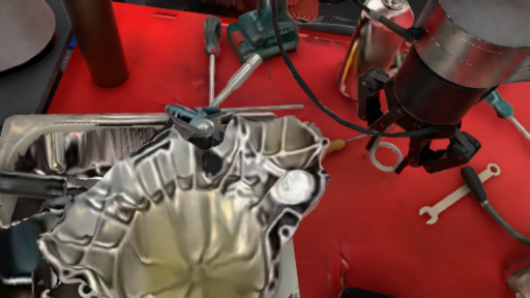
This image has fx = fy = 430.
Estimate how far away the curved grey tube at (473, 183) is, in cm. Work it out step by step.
Actual size ≈ 5.0 cm
Edges: (464, 166), (483, 200)
Size in the image = √((483 - 464)² + (200 - 166)²) = 39 px
Depth = focal length · actual size / size in the image = 430 · 5.0 / 39 = 55.1 cm
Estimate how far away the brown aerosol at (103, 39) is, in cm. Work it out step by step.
Actual size ≈ 5.3 cm
Edges: (78, 46), (119, 35)
Size in the image = √((119 - 78)² + (46 - 35)²) = 42 px
Depth = focal length · actual size / size in the image = 430 · 5.3 / 42 = 54.3 cm
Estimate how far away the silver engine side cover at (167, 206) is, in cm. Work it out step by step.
Actual size ≈ 24.9 cm
Edges: (65, 206), (316, 206)
Size in the image = 316 - 65 = 251 px
Depth = focal length · actual size / size in the image = 430 · 24.9 / 251 = 42.7 cm
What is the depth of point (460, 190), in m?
0.578
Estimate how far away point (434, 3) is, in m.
0.322
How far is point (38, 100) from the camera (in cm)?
52.2
